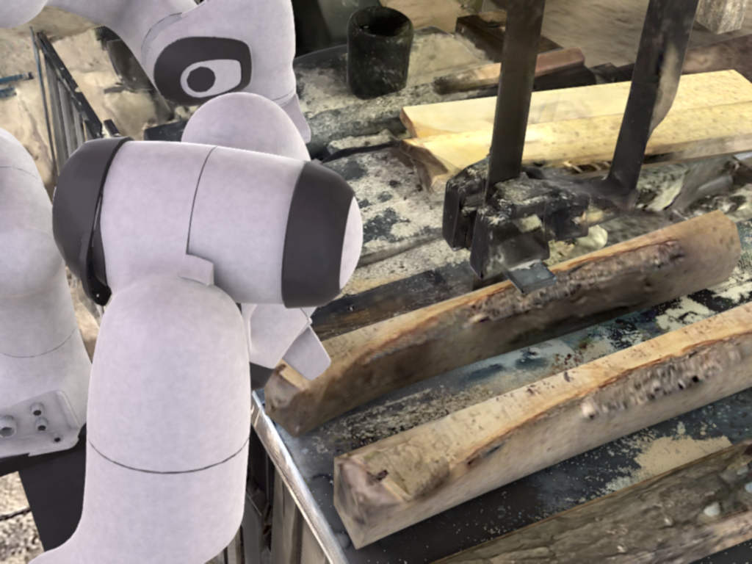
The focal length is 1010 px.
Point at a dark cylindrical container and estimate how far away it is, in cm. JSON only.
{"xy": [384, 48], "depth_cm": 191.7}
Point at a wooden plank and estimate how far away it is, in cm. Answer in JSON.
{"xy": [692, 151], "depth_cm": 181.8}
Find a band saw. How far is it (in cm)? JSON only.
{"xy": [501, 238], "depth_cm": 135.2}
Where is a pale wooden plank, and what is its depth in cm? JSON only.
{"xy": [546, 415], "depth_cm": 127.0}
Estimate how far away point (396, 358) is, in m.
1.385
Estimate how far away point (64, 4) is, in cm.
111.8
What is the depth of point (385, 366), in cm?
137.9
